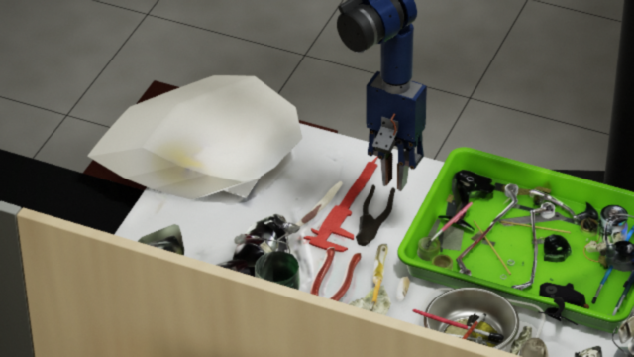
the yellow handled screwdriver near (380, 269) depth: 3.35 m.
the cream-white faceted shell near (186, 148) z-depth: 3.50 m.
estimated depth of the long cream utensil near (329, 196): 3.49 m.
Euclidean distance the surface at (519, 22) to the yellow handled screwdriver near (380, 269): 1.83 m.
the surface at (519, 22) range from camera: 5.07 m.
